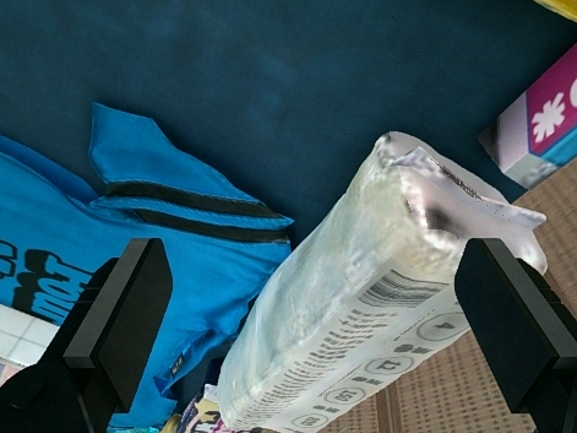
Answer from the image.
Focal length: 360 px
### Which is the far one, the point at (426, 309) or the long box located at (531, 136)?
the point at (426, 309)

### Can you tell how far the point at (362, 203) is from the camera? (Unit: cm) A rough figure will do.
roughly 19 centimeters

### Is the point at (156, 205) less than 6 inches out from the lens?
no

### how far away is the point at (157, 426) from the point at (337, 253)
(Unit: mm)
roughly 560 millimeters

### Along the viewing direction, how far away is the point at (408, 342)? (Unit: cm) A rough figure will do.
roughly 23 centimeters

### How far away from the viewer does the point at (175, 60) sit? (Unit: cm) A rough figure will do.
roughly 20 centimeters

